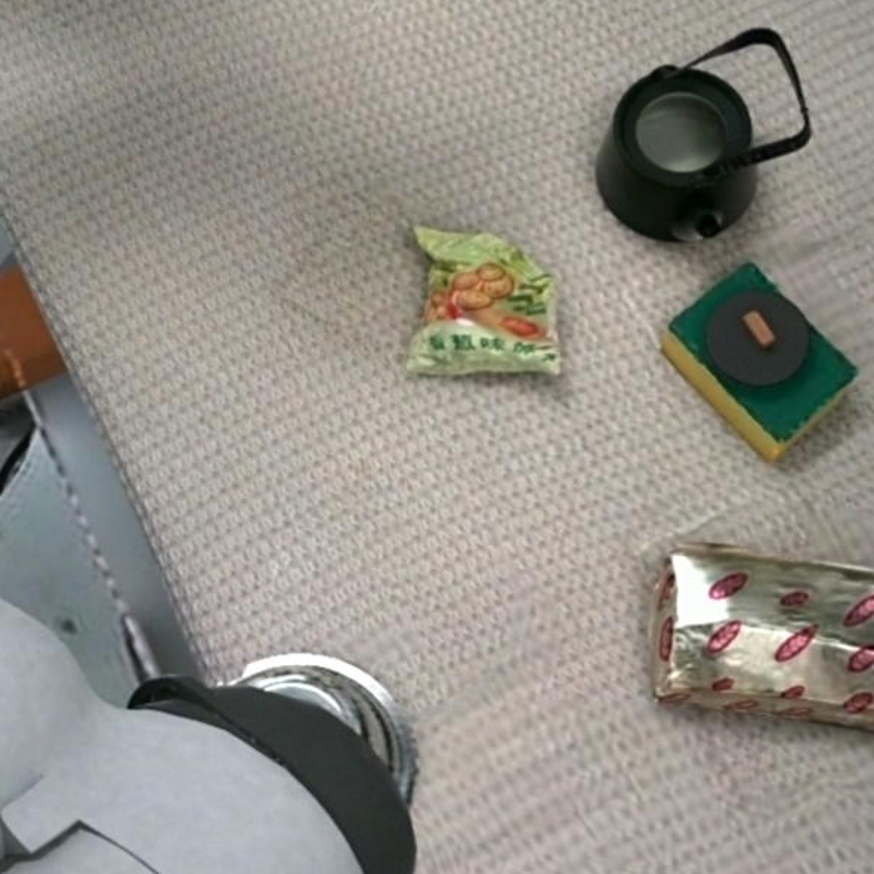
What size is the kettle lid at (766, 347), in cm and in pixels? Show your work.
Actual size: about 5.9 cm
Edge pixels: (721, 303), (794, 375)
Size in pixels = sqrt((794 - 721)^2 + (375 - 303)^2) = 103 px
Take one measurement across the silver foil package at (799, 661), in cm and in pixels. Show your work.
Actual size: about 8.6 cm
Edge pixels: (792, 720), (812, 560)
Size in pixels = sqrt((812 - 792)^2 + (720 - 560)^2) = 161 px
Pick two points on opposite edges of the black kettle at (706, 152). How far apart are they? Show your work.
Actual size: about 9.9 cm
Edge pixels: (670, 65), (735, 223)
Size in pixels = sqrt((735 - 670)^2 + (223 - 65)^2) = 171 px
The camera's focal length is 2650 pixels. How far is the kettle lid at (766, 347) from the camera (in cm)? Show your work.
Depth = focal length * actual size / size in pixels = 2650 * 5.9 / 103 = 151.8 cm
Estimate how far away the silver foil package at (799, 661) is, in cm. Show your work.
Depth = focal length * actual size / size in pixels = 2650 * 8.6 / 161 = 141.6 cm
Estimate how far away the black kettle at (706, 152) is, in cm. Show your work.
Depth = focal length * actual size / size in pixels = 2650 * 9.9 / 171 = 153.4 cm
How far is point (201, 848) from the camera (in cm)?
87.4
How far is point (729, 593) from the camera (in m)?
1.406
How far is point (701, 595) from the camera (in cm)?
140.7
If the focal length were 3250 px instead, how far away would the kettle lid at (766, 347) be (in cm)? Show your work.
Depth = focal length * actual size / size in pixels = 3250 * 5.9 / 103 = 186.2 cm
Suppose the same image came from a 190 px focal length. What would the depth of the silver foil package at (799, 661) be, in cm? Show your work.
Depth = focal length * actual size / size in pixels = 190 * 8.6 / 161 = 10.1 cm
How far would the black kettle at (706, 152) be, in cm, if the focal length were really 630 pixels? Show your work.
Depth = focal length * actual size / size in pixels = 630 * 9.9 / 171 = 36.5 cm
